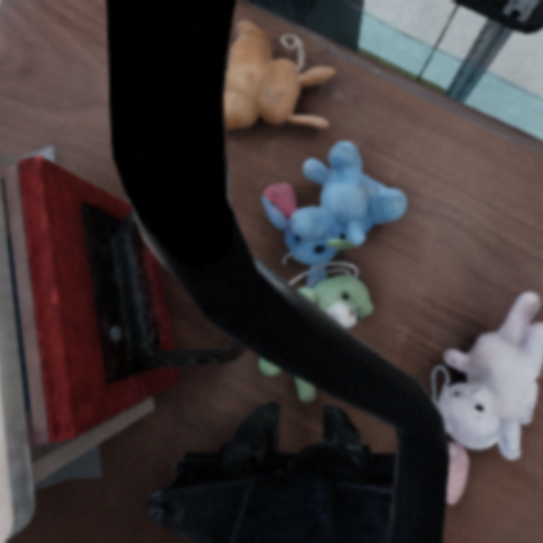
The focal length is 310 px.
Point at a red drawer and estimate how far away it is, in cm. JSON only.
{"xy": [108, 353], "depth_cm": 14.0}
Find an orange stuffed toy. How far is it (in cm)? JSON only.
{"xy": [276, 83], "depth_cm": 19.5}
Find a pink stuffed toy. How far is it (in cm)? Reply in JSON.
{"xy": [468, 417], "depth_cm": 16.8}
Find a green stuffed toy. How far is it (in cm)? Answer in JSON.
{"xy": [338, 296], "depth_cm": 17.2}
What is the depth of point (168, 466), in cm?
19.4
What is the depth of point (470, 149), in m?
0.215
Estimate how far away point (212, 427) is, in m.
0.197
